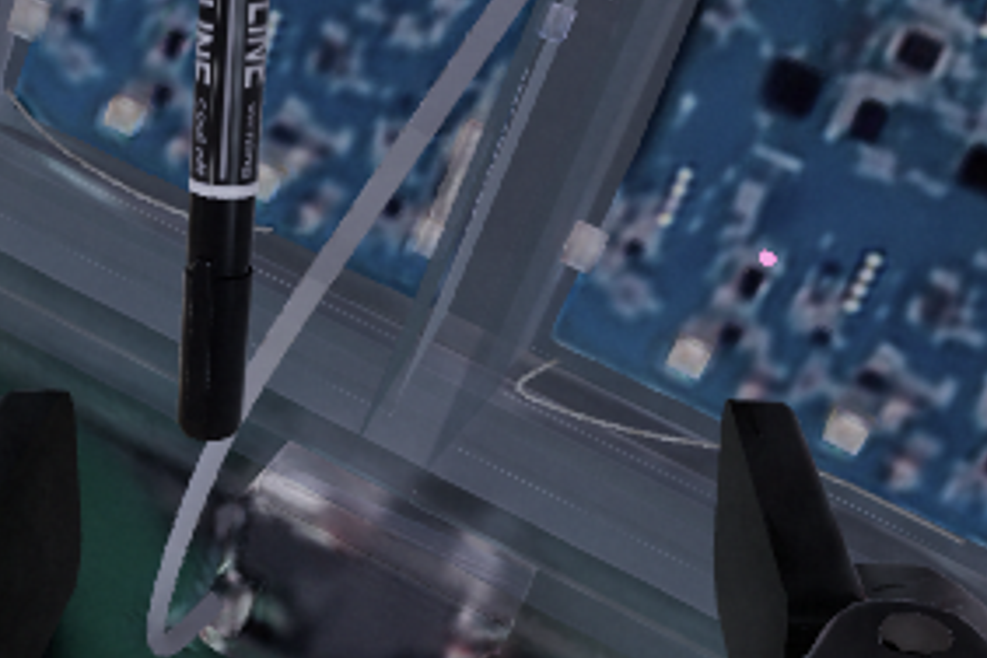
Tell me if the tool tip is pointed at the black marker pen at [236, 131] with no more than 2 cm of miss.
no
With respect to the gripper, is the spot at pixel [733, 99] located on the left or on the right?
right
how far forward along the tool axis is the black marker pen at [236, 131] relative to the finger tips
Give it in centimeters.
6.2 cm
how far do I still have to push forward to be even with the spot at pixel [733, 99]
Give it in centimeters.
15.4 cm
